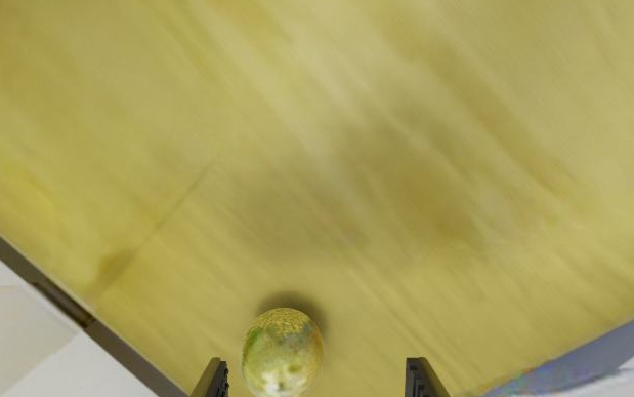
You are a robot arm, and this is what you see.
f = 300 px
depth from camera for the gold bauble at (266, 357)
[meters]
~0.160 m
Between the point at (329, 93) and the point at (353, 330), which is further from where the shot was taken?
the point at (353, 330)
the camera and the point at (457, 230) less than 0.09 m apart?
no
